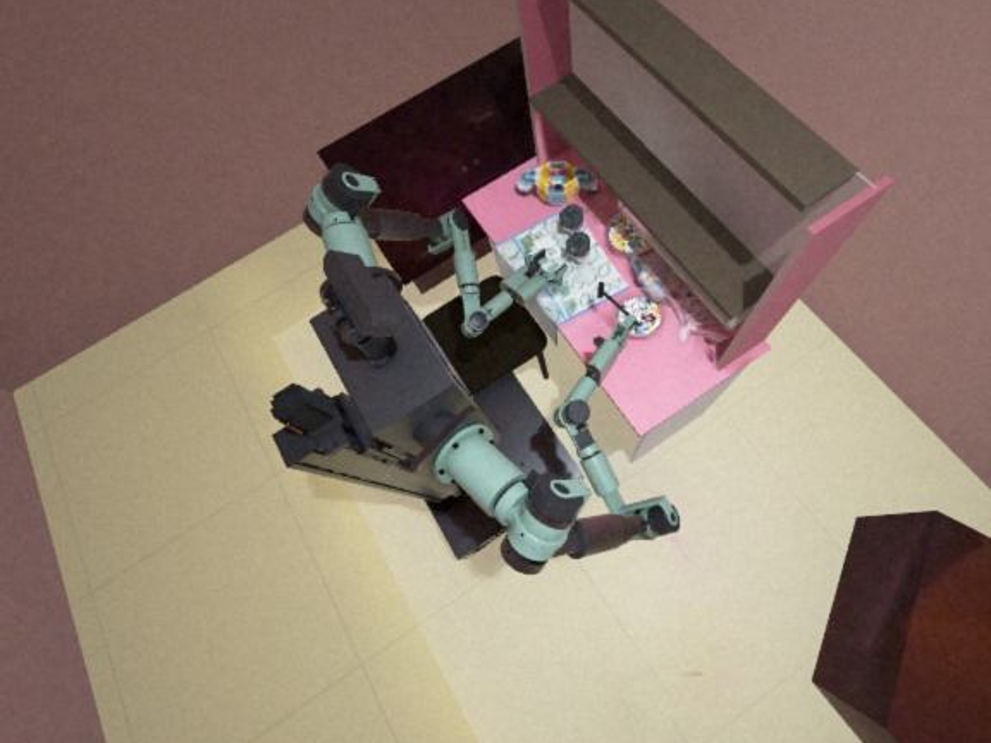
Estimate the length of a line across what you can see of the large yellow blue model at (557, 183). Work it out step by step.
True size ~ 27.3 cm
Edge pixels: (518, 183), (597, 183)
Size in pixels = 597 - 518 = 79 px
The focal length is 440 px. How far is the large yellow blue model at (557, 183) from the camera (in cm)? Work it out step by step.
Depth = focal length * true size / size in pixels = 440 * 27.3 / 79 = 152.1 cm
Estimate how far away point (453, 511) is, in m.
1.717
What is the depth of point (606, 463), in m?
1.044
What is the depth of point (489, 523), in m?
1.692
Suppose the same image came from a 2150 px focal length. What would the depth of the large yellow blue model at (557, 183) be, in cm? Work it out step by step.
Depth = focal length * true size / size in pixels = 2150 * 27.3 / 79 = 743.0 cm
